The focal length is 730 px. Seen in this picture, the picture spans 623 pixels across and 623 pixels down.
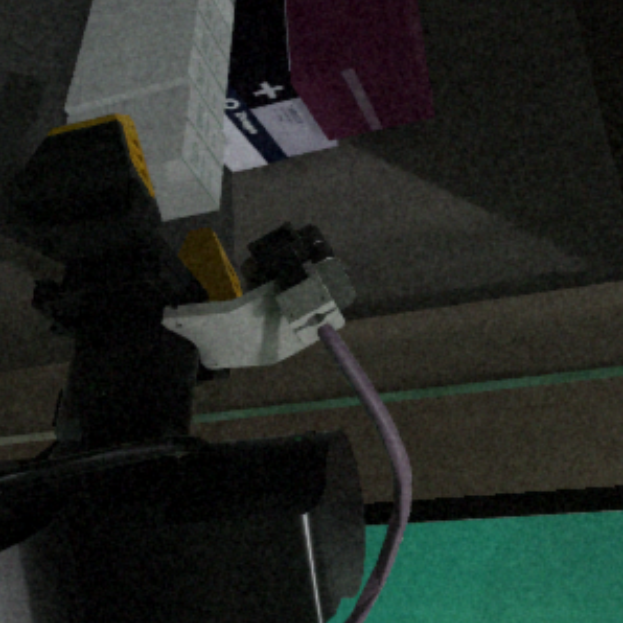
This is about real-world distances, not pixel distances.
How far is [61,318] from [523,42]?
0.45 m

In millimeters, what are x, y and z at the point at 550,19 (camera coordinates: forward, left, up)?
(586, -198, 240)

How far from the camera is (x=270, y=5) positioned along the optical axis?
20.67 inches

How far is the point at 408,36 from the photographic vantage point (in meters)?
0.48

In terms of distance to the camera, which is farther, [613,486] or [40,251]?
[613,486]

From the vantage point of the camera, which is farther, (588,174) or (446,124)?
(446,124)

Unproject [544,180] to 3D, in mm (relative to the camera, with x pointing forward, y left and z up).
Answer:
(557, -178, 100)

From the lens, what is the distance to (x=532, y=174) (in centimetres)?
56.1

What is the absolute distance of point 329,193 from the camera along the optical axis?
612 mm

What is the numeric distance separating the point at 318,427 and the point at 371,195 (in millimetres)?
203

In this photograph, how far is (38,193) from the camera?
30.2cm

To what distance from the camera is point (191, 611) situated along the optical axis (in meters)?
0.25

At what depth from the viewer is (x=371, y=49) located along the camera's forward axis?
0.49 meters

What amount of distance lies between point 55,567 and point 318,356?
1.084ft

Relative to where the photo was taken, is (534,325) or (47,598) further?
(534,325)

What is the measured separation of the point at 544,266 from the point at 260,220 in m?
0.23

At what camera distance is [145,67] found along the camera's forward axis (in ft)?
1.30
